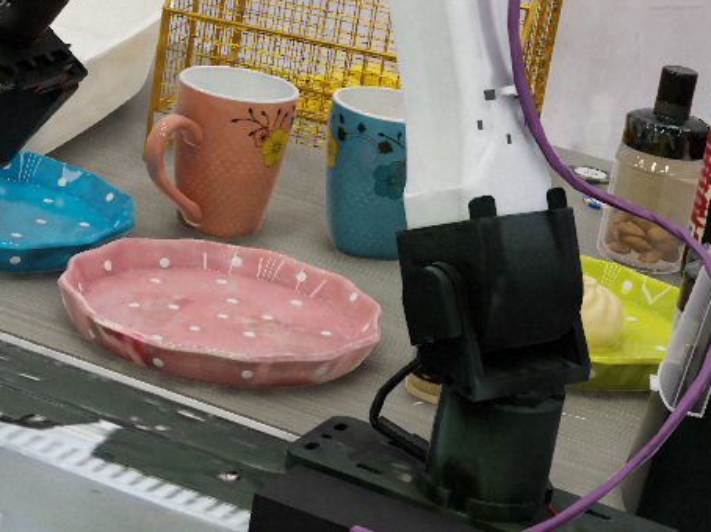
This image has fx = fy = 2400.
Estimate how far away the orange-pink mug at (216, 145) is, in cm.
170.4
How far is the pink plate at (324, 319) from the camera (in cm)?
142.5
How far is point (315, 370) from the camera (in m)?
1.387
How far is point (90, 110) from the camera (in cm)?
177.9
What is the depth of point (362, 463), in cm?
124.0
